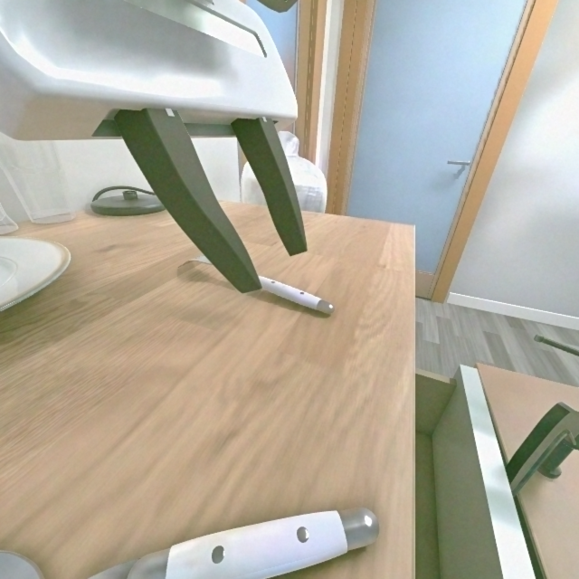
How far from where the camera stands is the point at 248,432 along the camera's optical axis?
141mm

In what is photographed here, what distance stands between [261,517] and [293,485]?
0.02 m

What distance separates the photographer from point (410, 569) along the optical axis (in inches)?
3.85

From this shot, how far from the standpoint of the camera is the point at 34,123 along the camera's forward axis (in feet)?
0.30

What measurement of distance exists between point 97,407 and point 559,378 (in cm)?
202.5

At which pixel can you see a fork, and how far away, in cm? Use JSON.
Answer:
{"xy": [284, 290], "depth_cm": 25.1}

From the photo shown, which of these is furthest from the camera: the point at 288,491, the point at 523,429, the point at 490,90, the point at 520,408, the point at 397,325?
the point at 490,90

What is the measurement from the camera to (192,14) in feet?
0.46

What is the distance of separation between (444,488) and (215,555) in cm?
28.6

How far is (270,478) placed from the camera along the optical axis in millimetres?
123

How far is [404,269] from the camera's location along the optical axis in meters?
0.34

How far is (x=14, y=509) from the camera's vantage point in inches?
4.29

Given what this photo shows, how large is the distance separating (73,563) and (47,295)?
239 millimetres

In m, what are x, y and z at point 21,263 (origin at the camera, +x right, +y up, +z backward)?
(-0.278, 0.027, -0.273)

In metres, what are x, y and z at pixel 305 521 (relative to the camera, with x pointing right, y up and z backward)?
(0.006, -0.088, -0.100)

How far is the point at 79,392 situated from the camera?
160 mm

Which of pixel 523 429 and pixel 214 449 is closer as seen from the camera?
pixel 214 449

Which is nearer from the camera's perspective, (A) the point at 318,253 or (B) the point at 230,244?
(B) the point at 230,244
